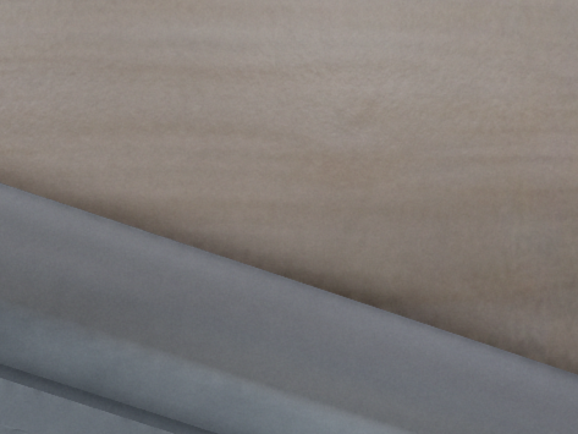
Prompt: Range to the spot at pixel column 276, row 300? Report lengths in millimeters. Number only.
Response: 144

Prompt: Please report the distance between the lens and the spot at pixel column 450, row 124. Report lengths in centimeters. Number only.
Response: 16.9

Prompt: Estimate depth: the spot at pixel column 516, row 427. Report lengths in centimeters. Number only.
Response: 11.5

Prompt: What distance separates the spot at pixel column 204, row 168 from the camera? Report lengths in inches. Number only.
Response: 6.6

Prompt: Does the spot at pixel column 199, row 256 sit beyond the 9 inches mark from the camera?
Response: no

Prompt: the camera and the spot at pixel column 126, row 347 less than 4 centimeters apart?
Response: no

